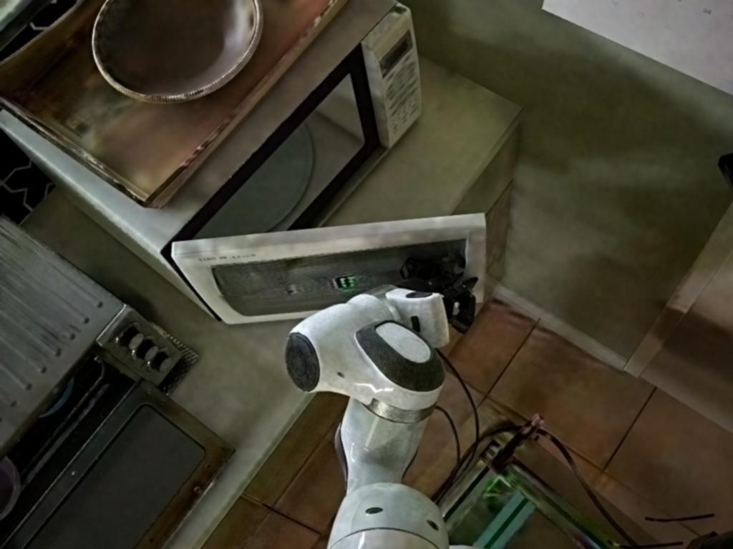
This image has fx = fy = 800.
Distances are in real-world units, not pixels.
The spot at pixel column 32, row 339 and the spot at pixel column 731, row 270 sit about 118 cm from each other.
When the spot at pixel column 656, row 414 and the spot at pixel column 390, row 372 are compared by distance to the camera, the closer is the spot at pixel column 390, row 372.
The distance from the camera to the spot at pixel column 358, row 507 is 69 cm.
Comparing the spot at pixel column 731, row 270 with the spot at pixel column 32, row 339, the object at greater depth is the spot at pixel column 731, row 270.
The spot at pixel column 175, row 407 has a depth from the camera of 124 cm.
